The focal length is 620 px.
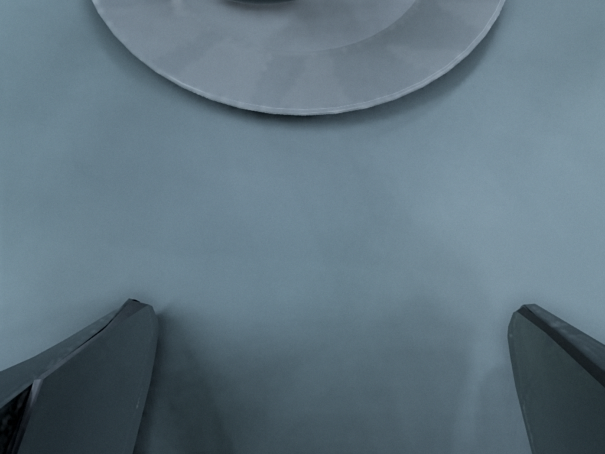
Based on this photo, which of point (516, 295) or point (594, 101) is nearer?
point (516, 295)

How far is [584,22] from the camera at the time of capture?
0.641 ft

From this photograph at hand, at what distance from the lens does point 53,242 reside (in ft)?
0.539

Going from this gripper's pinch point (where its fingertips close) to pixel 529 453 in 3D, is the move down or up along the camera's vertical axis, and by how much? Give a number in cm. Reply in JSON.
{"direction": "down", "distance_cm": 3.8}

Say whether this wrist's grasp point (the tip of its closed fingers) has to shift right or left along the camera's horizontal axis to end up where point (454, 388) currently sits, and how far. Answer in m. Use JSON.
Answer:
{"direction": "right", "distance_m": 0.032}

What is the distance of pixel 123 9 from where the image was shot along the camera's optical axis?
0.594 feet

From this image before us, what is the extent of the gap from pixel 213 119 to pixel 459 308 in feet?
0.282

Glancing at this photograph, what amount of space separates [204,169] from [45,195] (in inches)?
1.71

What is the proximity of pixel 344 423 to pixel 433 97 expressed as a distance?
0.315 feet

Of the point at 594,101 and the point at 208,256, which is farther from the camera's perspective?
the point at 594,101

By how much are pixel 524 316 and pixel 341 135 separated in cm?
7.3

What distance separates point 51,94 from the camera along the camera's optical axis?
18.0 centimetres

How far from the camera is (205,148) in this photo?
0.576 feet

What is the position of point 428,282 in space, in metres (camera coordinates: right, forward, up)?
(0.033, 0.164, -0.015)

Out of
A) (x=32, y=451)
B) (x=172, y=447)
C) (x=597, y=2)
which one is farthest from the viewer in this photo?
(x=597, y=2)

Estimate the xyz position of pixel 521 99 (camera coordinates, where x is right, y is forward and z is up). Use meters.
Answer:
(0.065, 0.185, 0.038)

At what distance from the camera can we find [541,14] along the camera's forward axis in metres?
0.196

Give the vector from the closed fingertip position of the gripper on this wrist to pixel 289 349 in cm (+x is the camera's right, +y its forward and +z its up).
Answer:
(-0.9, 1.3, -1.4)

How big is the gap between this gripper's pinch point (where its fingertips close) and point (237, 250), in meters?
0.033

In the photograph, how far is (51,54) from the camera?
0.605 ft

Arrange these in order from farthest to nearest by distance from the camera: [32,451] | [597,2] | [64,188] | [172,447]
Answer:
1. [597,2]
2. [64,188]
3. [172,447]
4. [32,451]

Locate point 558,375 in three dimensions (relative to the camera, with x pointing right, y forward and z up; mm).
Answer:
(47, 115, -27)

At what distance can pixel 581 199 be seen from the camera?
174 millimetres

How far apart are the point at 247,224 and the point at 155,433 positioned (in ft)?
0.188

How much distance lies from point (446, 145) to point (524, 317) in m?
0.062

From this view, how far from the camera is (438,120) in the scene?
7.13 inches

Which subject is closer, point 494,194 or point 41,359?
point 41,359
